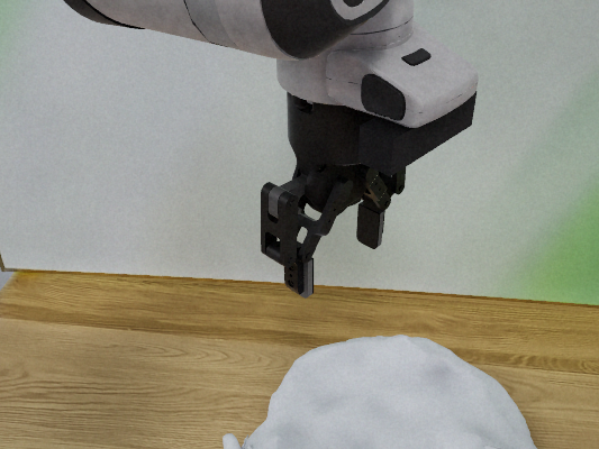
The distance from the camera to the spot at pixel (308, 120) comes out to 0.44m.
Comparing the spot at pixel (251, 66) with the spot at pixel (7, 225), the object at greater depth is the spot at pixel (7, 225).
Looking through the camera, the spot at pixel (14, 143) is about 0.78m away.
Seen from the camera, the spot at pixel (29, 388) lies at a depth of 0.73m.
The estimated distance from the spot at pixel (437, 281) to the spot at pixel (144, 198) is 0.37m.
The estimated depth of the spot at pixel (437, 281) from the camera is 0.83m.
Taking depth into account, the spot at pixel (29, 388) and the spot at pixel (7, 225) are 0.22m apart.
